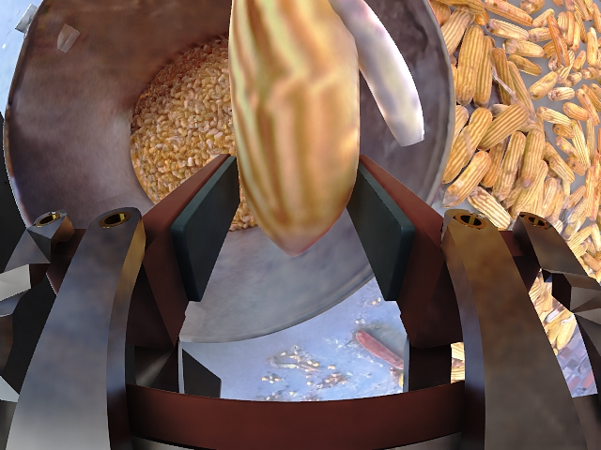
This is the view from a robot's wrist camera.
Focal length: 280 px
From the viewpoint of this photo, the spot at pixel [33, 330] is 138mm away.
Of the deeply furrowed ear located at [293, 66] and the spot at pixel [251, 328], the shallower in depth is the deeply furrowed ear located at [293, 66].
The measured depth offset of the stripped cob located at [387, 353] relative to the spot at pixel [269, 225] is 512mm.
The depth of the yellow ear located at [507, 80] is 470mm.
